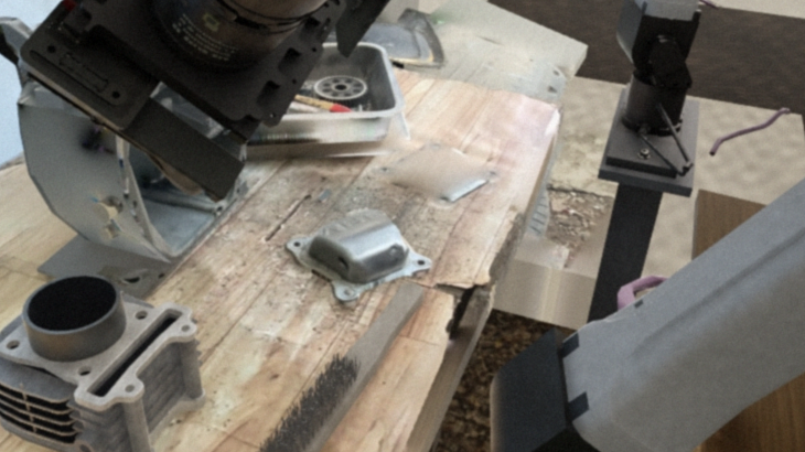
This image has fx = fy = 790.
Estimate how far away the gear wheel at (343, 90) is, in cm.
102.6
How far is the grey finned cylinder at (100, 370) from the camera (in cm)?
52.4
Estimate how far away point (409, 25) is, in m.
1.42
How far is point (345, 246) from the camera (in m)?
0.67
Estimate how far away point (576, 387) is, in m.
0.36
